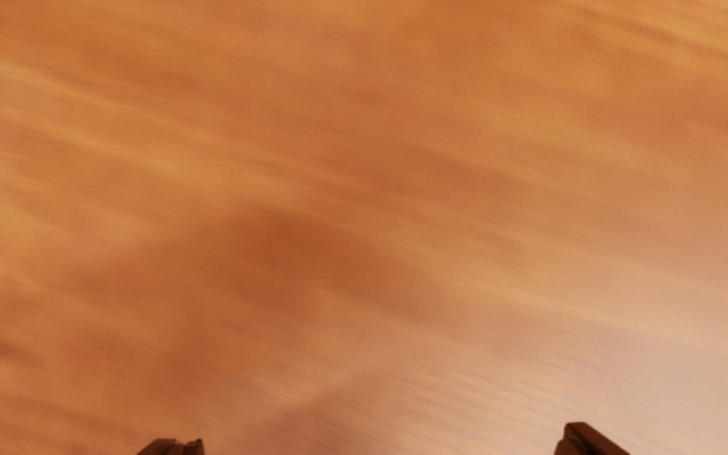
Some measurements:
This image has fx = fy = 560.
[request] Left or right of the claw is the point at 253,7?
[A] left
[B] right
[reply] [A]
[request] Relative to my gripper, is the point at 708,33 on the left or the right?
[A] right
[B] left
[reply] [A]
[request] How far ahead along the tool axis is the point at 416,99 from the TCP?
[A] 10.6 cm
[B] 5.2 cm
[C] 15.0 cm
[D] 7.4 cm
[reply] [C]
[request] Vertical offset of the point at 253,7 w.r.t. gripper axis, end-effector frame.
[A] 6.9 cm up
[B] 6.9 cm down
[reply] [A]
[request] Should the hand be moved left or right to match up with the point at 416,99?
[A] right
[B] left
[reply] [A]
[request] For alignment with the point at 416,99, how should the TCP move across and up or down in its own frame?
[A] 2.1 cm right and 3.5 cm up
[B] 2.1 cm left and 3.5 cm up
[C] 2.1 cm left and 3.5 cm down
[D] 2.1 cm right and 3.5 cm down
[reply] [A]
